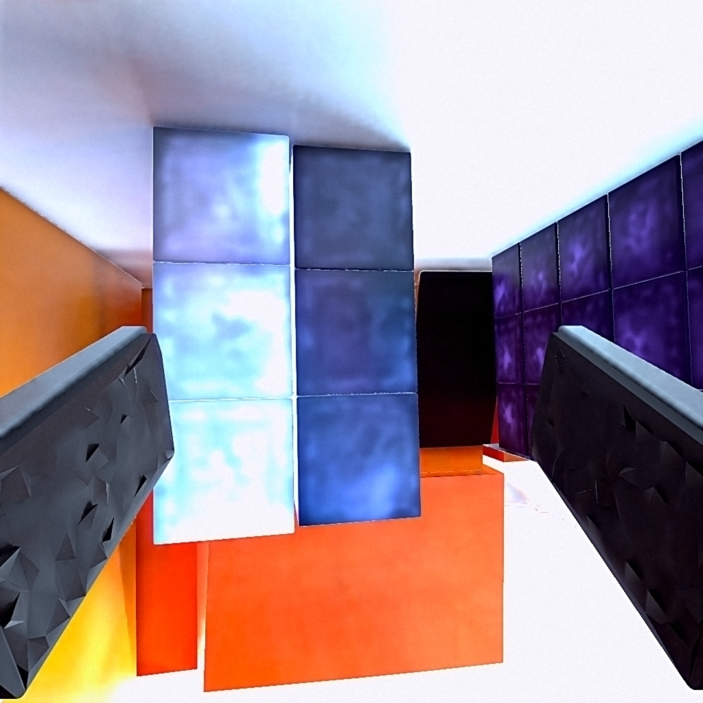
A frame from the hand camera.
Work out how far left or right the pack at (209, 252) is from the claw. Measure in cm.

4.5 to the left

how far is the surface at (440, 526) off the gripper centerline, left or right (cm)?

8.2 to the right

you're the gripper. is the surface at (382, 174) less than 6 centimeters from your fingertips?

no

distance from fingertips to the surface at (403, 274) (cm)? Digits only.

9.1

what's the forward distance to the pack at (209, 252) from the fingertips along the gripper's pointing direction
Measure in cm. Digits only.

7.5

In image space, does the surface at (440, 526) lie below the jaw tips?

yes

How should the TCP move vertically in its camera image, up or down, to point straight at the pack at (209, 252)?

up

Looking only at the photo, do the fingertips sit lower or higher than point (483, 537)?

higher

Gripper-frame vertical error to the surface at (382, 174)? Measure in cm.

3.8 up

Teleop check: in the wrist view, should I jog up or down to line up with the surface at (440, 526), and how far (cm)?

25.5 down

